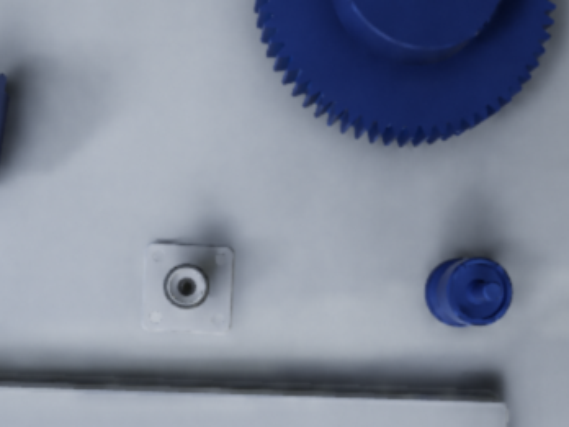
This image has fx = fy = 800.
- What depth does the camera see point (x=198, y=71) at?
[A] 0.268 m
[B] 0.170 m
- B
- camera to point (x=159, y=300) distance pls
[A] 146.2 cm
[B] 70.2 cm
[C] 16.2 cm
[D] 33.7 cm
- C
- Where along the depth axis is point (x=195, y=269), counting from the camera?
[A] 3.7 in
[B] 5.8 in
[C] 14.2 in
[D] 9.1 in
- B
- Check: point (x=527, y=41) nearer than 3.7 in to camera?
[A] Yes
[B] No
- B
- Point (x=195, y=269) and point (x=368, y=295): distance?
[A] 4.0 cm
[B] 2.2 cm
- A
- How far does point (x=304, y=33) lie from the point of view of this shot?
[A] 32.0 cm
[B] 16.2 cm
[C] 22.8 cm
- B
